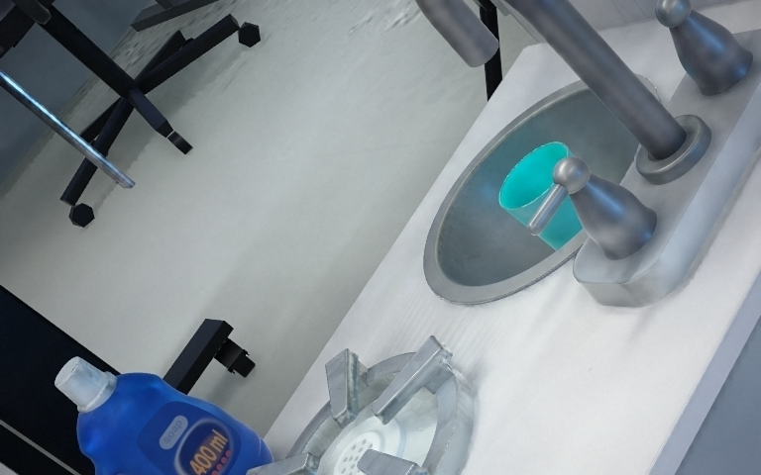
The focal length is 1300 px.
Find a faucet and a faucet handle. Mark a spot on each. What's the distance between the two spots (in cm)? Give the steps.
Faucet: at (558, 16), depth ~ 56.5 cm
Faucet handle: at (696, 46), depth ~ 60.9 cm
Gap across the image ~ 7.1 cm
Depth gap = 60.9 - 56.5 = 4.4 cm
Straight-line distance = sqrt(gap across the image**2 + depth gap**2) = sqrt(7.1**2 + 4.4**2) = 8.4 cm
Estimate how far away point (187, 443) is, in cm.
68.3
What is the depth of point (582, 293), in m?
0.622
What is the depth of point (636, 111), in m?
0.589
